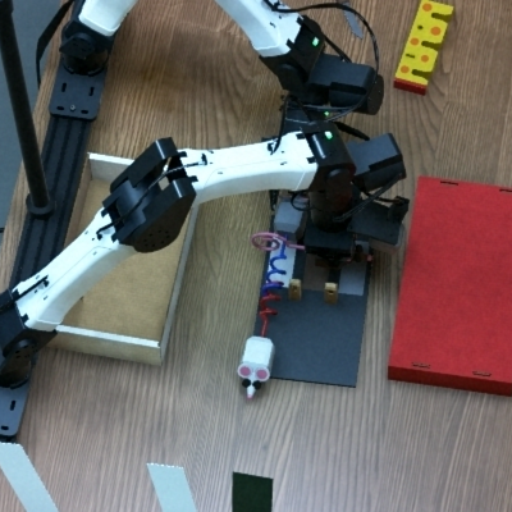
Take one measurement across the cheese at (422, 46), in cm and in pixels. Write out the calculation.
True span ≈ 4.7 cm
Opposite edges: (407, 41), (437, 52)
Span in the image = sqrt((437 - 407)^2 + (52 - 41)^2) = 32 px
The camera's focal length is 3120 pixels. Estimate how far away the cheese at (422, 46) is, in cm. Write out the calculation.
Distance = focal length * true span / span in the image = 3120 * 4.7 / 32 = 458.2 cm
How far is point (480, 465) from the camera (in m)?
4.166
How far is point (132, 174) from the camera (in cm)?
397.4
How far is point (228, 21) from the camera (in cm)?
451.1
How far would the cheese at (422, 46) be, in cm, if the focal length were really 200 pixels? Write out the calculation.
Distance = focal length * true span / span in the image = 200 * 4.7 / 32 = 29.4 cm
